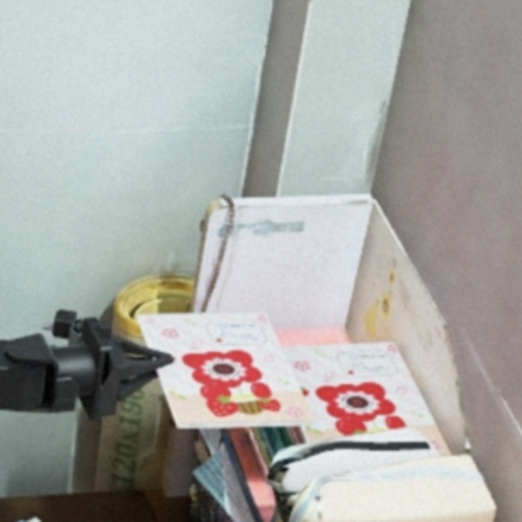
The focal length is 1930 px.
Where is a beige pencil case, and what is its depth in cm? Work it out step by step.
Pixel: (347, 516)
Opposite edges: (289, 517), (494, 511)
Apparent size = √((494 − 289)² + (517 − 511)²) = 205 px
Physical size ≈ 21.2 cm
Distance = focal length × physical size / apparent size = 1930 × 21.2 / 205 = 199.6 cm
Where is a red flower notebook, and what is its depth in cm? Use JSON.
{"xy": [235, 364], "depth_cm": 220.4}
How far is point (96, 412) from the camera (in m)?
2.18
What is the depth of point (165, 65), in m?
2.41
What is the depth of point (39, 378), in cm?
213.8
